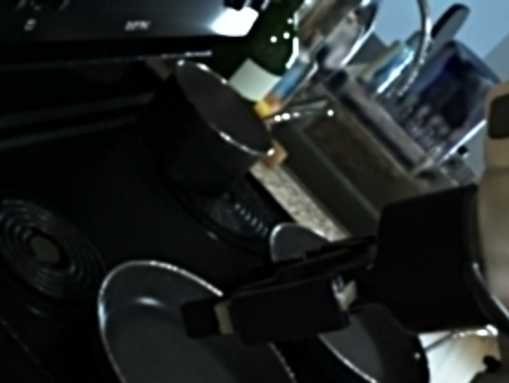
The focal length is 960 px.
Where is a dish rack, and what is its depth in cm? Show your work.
Pixel: (418, 160)
Opposite edges: (384, 150), (419, 117)
Size in pixels = √((419 − 384)² + (150 − 117)²) = 48 px
Real size ≈ 11.2 cm
Depth = focal length × real size ÷ size in pixels = 960 × 11.2 ÷ 48 = 224.0 cm
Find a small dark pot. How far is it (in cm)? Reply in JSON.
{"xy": [216, 149], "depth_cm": 125.8}
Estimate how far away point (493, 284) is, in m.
0.463
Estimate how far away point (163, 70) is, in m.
1.398
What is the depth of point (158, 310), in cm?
105.2
